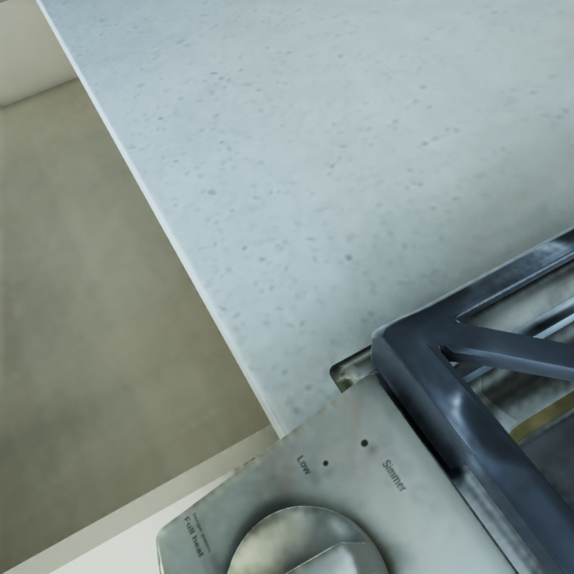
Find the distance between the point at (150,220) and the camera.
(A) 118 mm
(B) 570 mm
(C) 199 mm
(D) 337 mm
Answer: (B)
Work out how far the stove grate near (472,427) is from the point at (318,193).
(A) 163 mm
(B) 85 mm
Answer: (A)
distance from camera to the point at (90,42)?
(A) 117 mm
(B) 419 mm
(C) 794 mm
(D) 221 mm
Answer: (B)
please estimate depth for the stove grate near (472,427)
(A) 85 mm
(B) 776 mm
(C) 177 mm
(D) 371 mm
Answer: (C)
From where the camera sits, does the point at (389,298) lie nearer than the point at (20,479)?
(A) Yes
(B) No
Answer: (A)
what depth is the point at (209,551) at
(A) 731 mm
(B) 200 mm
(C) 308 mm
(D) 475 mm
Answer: (B)
